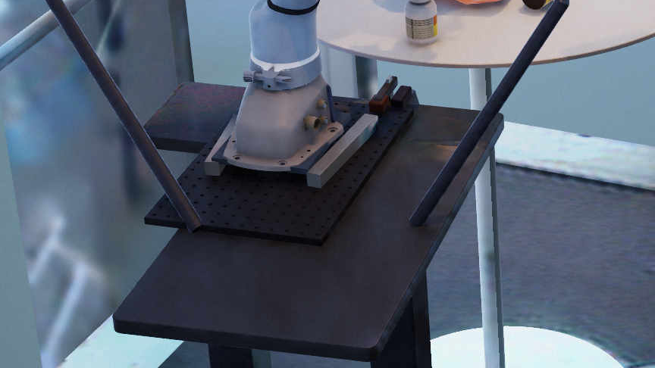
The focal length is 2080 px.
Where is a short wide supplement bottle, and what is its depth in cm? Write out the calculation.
Location: (422, 30)
Edge pixels: (420, 3), (422, 43)
Apparent span = √((422 − 420)² + (43 − 3)²) = 40 px
Actual span ≈ 7.5 cm
Distance = focal length × actual span / apparent span = 2080 × 7.5 / 40 = 390.0 cm
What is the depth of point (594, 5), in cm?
385.3
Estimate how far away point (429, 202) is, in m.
3.26
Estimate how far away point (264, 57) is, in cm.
341.9
